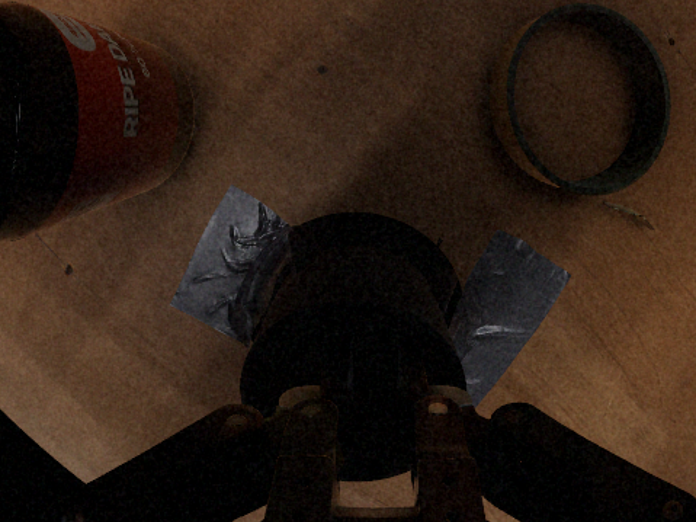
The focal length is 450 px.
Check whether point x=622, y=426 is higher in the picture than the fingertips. no
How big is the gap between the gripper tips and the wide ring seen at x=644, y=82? approx. 175 millimetres
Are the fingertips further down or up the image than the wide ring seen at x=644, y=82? down
